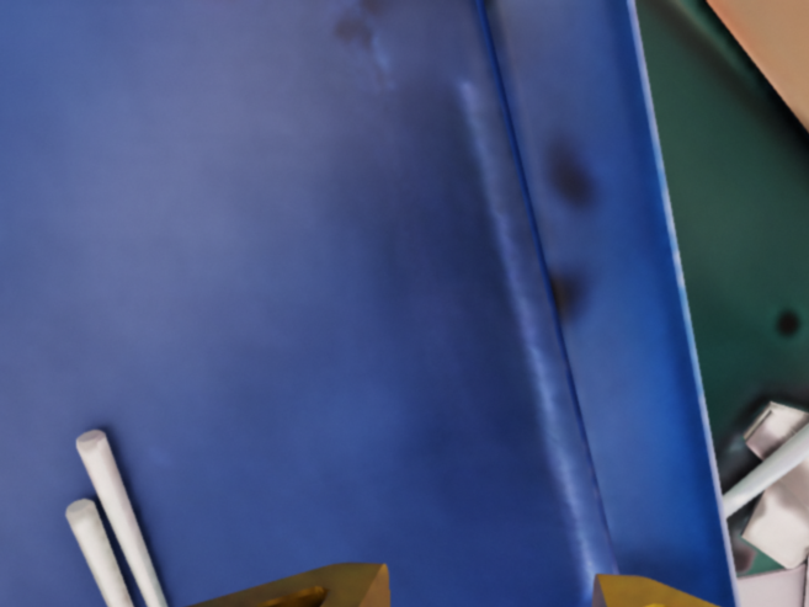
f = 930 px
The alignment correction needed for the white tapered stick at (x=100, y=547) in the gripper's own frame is 8 cm left and 6 cm down.
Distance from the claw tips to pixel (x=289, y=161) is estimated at 10 cm.
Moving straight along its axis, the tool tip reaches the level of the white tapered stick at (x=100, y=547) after 7 cm.
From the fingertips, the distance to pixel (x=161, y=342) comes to 11 cm.
